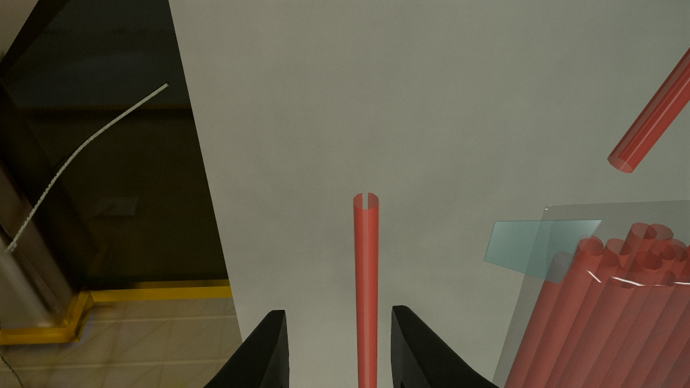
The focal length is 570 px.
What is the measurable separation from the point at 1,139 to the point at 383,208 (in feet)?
3.53

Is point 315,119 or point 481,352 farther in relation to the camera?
point 481,352

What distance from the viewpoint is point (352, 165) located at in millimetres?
116

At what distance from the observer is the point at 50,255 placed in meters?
1.14

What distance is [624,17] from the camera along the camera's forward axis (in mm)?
98

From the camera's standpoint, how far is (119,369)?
1132 millimetres

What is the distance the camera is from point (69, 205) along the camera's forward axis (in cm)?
110.7

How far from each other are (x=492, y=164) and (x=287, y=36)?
0.05 meters

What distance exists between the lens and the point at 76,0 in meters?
0.85

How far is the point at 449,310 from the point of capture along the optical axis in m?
0.15

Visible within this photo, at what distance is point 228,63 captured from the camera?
0.331 feet

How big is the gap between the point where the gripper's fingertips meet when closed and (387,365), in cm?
5.4

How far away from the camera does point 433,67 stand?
10.3cm

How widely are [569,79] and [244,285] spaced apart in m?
0.09

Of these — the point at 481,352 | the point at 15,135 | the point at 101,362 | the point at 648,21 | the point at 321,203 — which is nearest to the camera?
the point at 648,21

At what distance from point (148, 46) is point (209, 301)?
593 mm

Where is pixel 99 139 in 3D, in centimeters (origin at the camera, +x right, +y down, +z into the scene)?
(-43.5, -9.6, 101.1)

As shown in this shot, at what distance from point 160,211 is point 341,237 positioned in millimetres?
1060

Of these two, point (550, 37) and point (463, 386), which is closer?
point (463, 386)

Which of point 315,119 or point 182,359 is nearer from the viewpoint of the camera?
point 315,119

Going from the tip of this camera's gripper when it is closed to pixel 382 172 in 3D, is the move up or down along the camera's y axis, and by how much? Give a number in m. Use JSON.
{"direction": "up", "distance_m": 0.033}

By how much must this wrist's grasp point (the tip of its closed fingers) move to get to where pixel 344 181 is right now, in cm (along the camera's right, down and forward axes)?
(0.1, -3.1, 0.3)

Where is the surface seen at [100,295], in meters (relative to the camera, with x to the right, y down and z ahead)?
(-0.534, 0.222, 1.249)

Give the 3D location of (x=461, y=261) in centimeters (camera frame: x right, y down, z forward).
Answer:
(2.8, 1.6, 13.6)

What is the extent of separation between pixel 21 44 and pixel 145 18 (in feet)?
0.67

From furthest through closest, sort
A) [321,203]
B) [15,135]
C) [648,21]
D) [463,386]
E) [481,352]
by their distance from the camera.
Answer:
[15,135]
[481,352]
[321,203]
[648,21]
[463,386]

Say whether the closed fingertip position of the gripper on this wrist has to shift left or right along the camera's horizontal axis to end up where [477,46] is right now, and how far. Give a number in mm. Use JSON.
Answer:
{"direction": "right", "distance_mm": 24}
